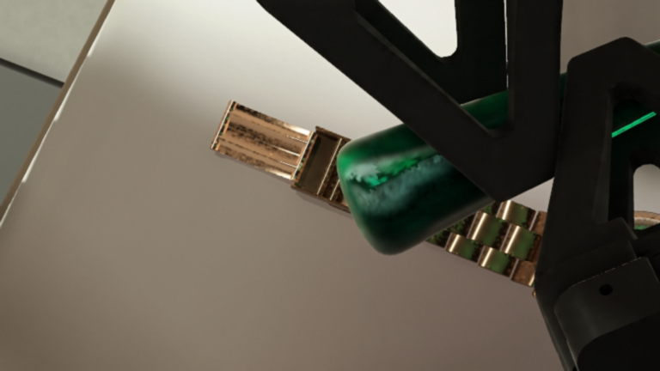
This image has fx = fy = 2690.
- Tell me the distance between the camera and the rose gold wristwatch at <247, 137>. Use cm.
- 70 cm
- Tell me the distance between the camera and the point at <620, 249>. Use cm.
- 50 cm
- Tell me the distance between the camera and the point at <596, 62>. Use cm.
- 57 cm
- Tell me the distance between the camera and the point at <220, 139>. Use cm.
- 70 cm
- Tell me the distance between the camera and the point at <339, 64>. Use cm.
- 53 cm
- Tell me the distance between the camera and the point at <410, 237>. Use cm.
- 57 cm
